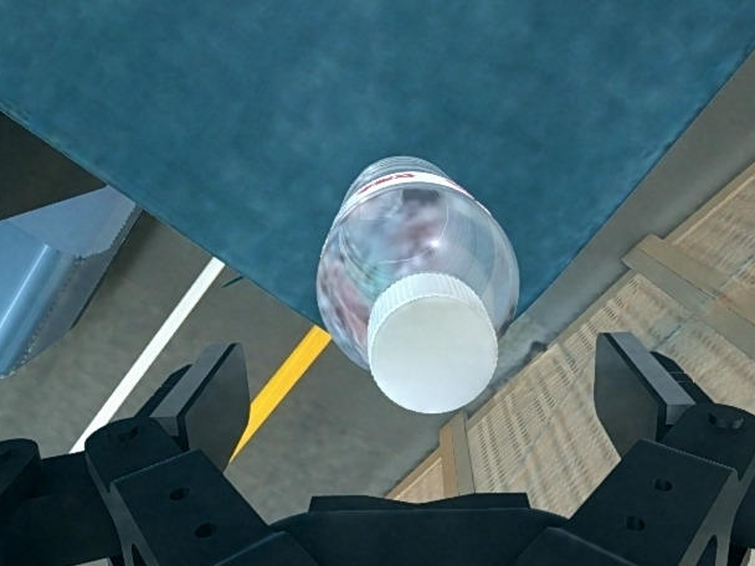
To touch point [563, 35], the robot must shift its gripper eight centimetres to the right, ten centimetres up and twenty centimetres forward.
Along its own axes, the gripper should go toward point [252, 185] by ten centimetres to the left and two centimetres up.
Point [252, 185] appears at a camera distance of thirty-four centimetres.
